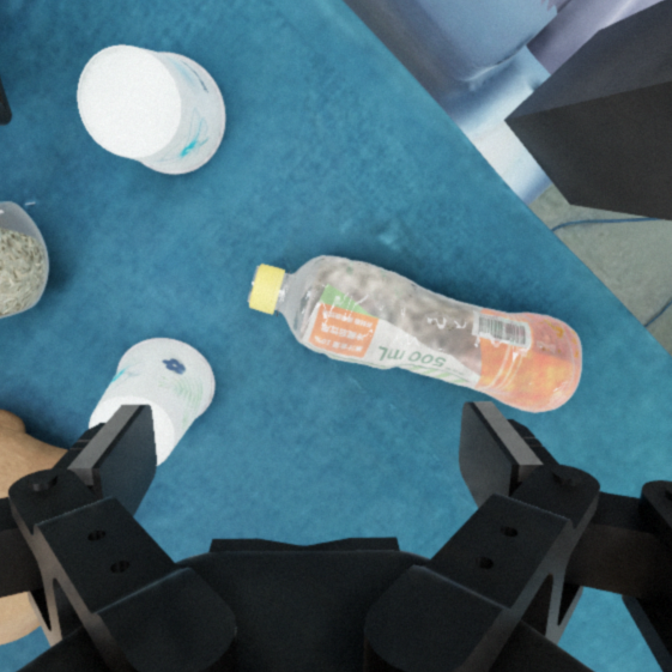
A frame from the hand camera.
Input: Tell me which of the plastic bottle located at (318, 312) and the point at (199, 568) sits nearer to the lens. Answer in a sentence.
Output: From the camera's viewpoint, the closer of the plastic bottle located at (318, 312) and the point at (199, 568) is the point at (199, 568).
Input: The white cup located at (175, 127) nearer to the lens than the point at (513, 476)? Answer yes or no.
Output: No.
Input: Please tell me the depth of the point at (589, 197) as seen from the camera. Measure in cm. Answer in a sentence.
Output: From where the picture was taken, the point at (589, 197) is about 63.2cm away.
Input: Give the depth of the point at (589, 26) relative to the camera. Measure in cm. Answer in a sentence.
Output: Looking through the camera, the point at (589, 26) is about 66.7cm away.
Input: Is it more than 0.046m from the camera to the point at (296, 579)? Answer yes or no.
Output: Yes.
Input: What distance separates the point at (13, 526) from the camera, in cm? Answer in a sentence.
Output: The z-distance from the camera to the point at (13, 526) is 9.6cm.
